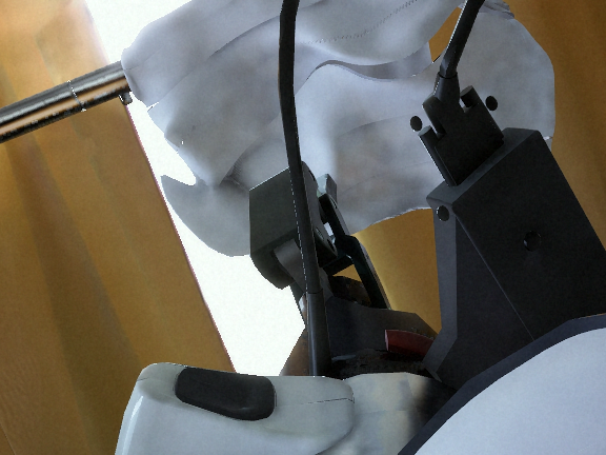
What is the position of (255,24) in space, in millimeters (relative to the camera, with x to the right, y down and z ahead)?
(-30, -126, 629)

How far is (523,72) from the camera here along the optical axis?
636 millimetres

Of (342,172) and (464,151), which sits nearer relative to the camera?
(464,151)

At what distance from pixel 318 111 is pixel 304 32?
4.9 centimetres

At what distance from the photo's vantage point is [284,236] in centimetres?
38.1

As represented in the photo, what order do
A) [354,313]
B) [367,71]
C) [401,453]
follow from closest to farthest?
[401,453], [354,313], [367,71]

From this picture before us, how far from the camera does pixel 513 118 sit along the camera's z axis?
62.8 centimetres

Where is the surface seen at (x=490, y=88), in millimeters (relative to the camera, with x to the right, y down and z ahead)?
(117, -86, 627)

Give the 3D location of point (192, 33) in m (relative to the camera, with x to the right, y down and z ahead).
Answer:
(-0.069, -0.121, 0.634)

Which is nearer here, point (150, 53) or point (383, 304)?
point (383, 304)

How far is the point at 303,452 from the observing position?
11.63 inches

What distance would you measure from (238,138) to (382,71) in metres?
0.122

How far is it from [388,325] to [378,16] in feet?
0.994

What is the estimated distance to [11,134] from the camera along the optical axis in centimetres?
67.0

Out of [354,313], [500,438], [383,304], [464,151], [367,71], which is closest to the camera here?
[500,438]

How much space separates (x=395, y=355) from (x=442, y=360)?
0.026 metres

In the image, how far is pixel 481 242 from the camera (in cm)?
30.2

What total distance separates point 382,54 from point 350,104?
0.041m

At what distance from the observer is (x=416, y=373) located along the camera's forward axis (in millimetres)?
336

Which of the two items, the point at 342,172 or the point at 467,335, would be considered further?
the point at 342,172

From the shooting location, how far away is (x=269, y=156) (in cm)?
65.0

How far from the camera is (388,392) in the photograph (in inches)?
12.34

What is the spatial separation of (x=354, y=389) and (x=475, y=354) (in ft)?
0.134
